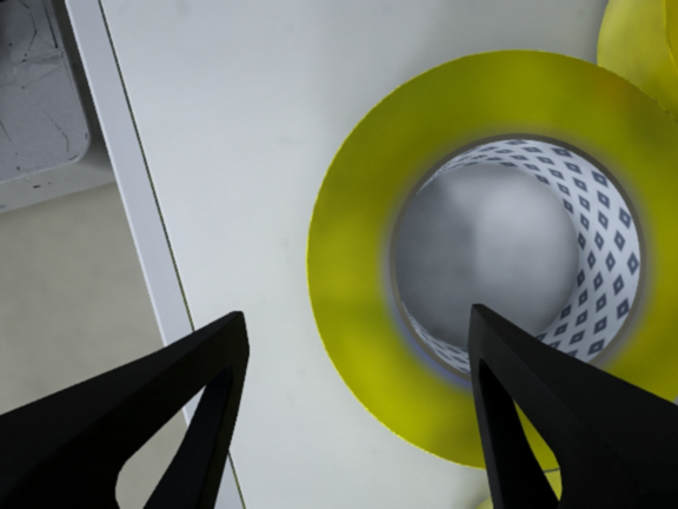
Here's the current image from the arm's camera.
Q: The spot at (204, 420) and the bright yellow tape roll @ (656, 310): which is further from the camera?
A: The bright yellow tape roll @ (656, 310).
Q: Which has the larger distance to the camera, the spot at (646, 243) or the spot at (62, 72)?
A: The spot at (62, 72).
Q: Estimate the real-world distance between the spot at (62, 72) and the bright yellow tape roll @ (656, 310). Answer in centimetres. Round it.
A: About 98 centimetres.
Q: How far do you reckon the spot at (563, 458) is from the spot at (366, 271) in centimetres? Round it.
A: About 9 centimetres.
Q: Note to self: check how much farther the spot at (611, 92) is from the camera than the spot at (563, 458). Answer in centimetres. Round it.
A: About 8 centimetres.
Q: how far the spot at (646, 243) from the spot at (204, 420)
Answer in centimetres. Round it.
A: About 14 centimetres.
